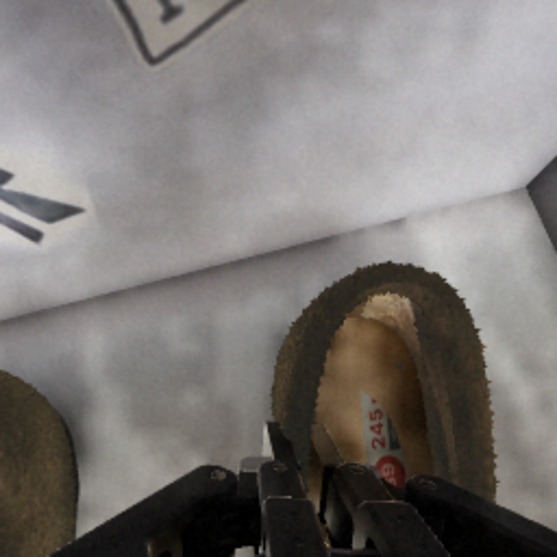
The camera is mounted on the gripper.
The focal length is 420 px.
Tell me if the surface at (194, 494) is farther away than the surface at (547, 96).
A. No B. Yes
A
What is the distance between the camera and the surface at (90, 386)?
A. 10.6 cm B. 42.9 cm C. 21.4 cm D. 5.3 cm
C
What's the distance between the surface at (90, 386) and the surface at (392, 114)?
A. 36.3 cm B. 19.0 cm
B
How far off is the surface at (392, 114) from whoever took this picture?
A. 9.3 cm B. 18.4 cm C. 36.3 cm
B
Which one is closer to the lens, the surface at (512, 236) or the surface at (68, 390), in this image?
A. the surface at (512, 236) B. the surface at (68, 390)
B
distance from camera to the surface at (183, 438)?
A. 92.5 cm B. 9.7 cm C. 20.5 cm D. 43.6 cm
C
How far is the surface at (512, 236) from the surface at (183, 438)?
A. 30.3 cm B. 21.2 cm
B
